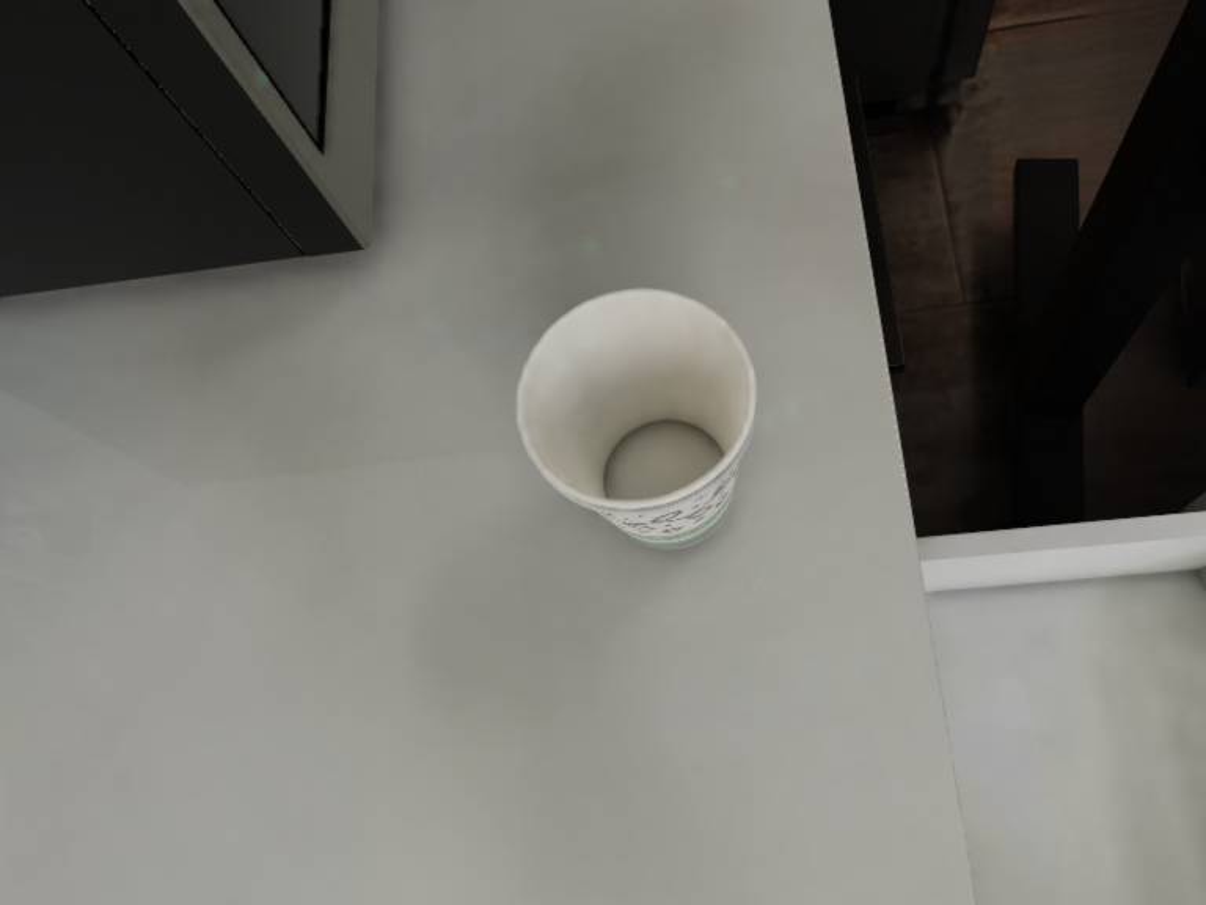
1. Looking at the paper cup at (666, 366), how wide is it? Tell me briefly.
9.0 centimetres or so.
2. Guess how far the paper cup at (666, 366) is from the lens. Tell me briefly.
I'd estimate 43.1 centimetres.
